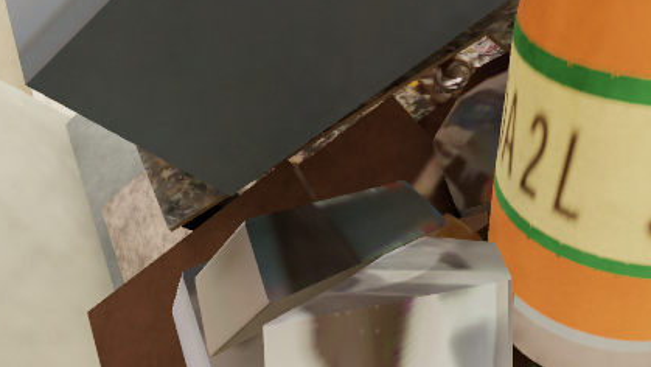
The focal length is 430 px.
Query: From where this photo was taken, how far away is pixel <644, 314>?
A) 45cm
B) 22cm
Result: B
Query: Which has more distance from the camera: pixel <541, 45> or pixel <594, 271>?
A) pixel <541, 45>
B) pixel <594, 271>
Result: B
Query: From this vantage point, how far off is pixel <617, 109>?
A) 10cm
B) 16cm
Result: B
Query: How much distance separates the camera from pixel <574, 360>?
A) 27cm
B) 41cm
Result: A
